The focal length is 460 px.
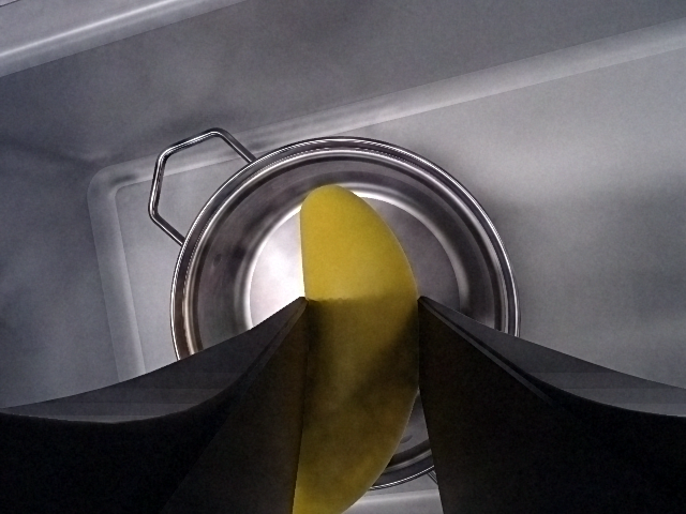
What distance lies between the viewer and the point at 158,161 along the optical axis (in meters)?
0.141

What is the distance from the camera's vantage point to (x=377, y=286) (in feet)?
0.327

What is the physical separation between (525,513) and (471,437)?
1.9cm

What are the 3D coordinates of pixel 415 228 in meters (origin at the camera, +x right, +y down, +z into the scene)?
(0.024, -0.009, 0.152)

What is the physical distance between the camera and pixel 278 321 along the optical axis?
0.263 feet

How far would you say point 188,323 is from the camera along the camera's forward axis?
13.9 centimetres

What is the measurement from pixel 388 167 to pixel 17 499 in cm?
12.0

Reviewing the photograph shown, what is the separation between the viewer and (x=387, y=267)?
10.2 centimetres

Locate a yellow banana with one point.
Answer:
(373, 290)

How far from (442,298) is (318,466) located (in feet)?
0.236

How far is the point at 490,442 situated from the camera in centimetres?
6.1

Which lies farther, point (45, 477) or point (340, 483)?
point (340, 483)

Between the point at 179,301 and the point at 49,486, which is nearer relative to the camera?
the point at 49,486

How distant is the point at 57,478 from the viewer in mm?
19

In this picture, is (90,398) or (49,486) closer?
(49,486)

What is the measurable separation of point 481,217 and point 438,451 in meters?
0.060

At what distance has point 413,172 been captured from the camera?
127mm

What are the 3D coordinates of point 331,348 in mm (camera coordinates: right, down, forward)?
(-2, 20, 99)
